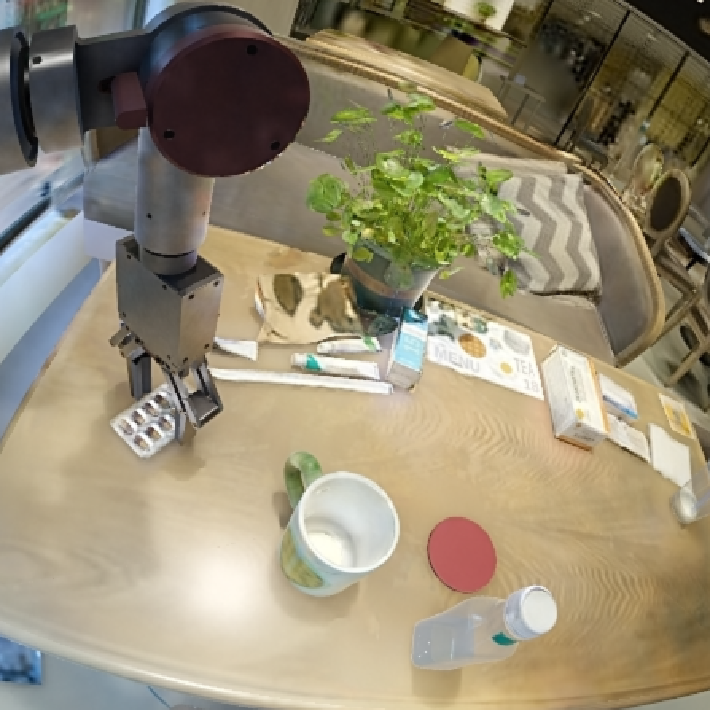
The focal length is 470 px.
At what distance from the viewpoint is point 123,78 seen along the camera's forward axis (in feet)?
0.54

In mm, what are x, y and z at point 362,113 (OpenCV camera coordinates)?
(14, -310, 549)

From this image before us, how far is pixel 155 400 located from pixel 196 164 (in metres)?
0.35

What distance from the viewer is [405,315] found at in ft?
2.12

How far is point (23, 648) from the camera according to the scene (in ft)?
2.25

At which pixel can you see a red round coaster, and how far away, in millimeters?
[468, 562], 467 millimeters

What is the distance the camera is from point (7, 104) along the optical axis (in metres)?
0.13

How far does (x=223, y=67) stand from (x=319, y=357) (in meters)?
0.44

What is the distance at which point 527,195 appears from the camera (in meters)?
1.36

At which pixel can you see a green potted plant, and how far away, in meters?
(406,260), 0.596 meters

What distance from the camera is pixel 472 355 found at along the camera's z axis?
2.321 feet

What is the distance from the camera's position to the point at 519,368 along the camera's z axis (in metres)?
0.73

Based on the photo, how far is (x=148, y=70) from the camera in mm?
152

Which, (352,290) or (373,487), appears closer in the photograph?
(373,487)

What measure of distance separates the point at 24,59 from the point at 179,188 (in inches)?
4.84

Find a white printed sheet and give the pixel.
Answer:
(510,370)

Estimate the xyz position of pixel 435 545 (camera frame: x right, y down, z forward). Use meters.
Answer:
(0.089, 0.202, 0.469)

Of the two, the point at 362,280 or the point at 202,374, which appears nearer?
the point at 202,374

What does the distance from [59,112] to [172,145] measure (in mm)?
55

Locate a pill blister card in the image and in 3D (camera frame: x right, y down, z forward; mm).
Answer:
[148,421], at (-211, 65, 444)

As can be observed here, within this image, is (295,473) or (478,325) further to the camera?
(478,325)

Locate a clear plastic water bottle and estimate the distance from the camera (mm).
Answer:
[470, 629], 311 mm
